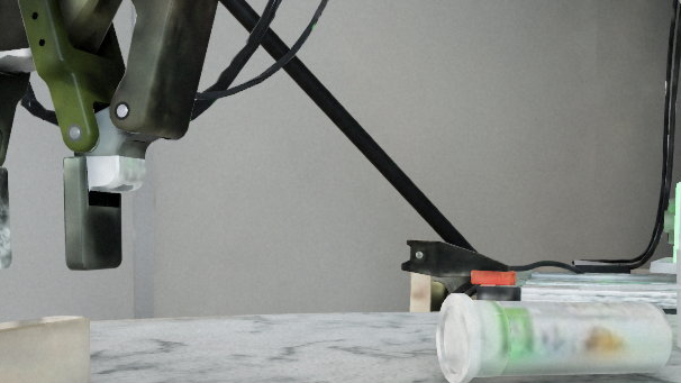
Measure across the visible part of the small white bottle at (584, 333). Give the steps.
True size ≈ 2.8 cm
Edges: (584, 302), (584, 374)
Size in pixels = 374 - 302 = 72 px
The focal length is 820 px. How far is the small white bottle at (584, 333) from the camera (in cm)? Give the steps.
Distance = focal length × true size / size in pixels = 820 × 2.8 / 72 = 31.9 cm
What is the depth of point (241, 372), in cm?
33.5
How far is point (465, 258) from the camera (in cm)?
74.3
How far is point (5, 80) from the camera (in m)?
0.294
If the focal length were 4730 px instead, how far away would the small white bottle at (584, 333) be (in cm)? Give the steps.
Distance = focal length × true size / size in pixels = 4730 × 2.8 / 72 = 183.9 cm
